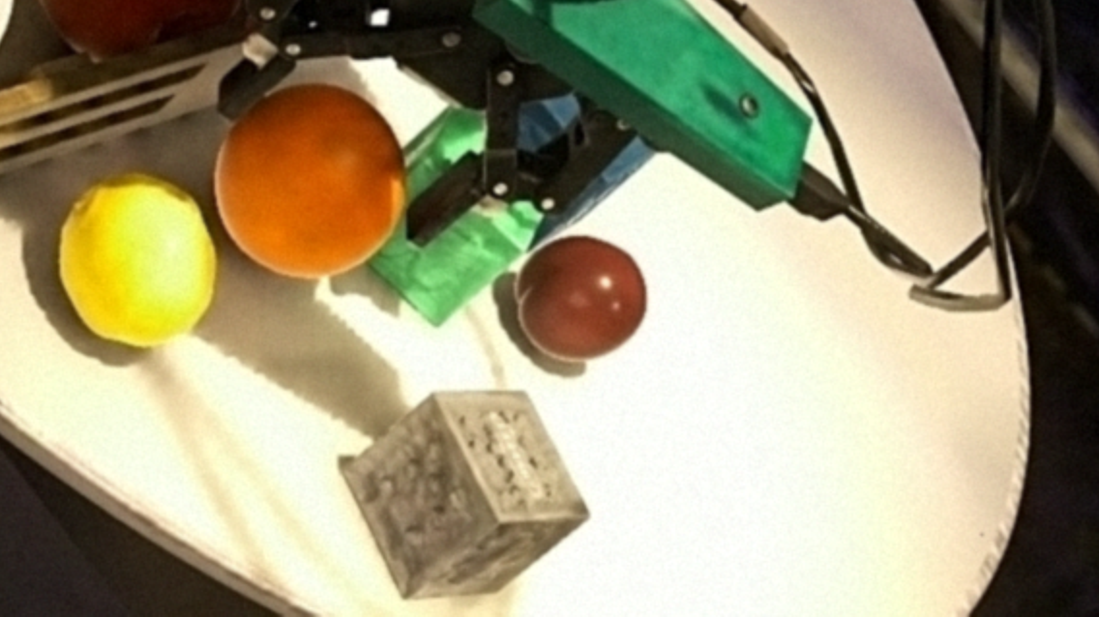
The actual distance between the dark red fruit located at (x=598, y=314) and the yellow fruit located at (x=161, y=248) is close to 0.8 ft.
Measured from the camera, the dark red fruit located at (x=598, y=314) is 4.8 ft away.
Along the camera's viewing axis, the yellow fruit located at (x=161, y=248) is 4.2 ft out.
To fit around the yellow fruit located at (x=161, y=248), the fingers should spread 0.2 ft.
